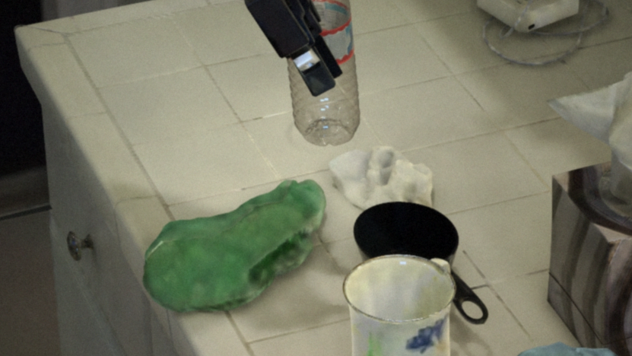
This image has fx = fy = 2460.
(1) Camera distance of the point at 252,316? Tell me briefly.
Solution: I'd estimate 2.09 meters.
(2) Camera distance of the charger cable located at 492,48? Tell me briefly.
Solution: I'd estimate 2.45 meters.
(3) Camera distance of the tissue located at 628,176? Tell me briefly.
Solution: I'd estimate 1.98 meters.
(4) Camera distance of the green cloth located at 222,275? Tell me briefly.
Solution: I'd estimate 2.09 meters.
